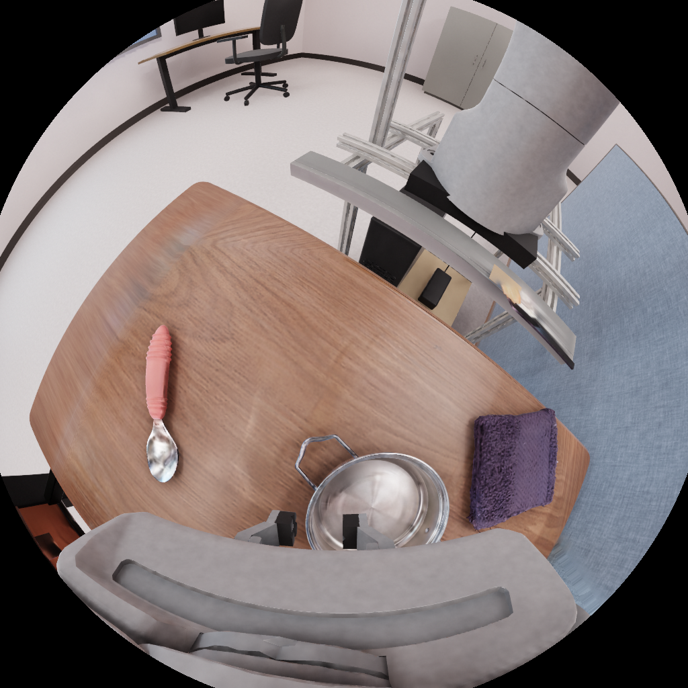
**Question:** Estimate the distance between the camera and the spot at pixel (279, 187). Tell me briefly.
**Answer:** It's roughly 1.050 m from the lens.

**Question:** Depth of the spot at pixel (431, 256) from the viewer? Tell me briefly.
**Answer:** About 0.823 m from the camera.

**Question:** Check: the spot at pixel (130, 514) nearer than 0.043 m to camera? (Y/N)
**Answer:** N.

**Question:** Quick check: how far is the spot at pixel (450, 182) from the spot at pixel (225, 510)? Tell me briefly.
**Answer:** My estimate is 0.370 m.

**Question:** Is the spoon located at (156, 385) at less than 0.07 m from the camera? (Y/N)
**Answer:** N.

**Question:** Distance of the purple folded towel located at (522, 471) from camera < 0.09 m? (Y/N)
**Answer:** N.

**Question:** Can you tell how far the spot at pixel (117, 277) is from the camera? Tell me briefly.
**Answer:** I'd say 0.193 m.

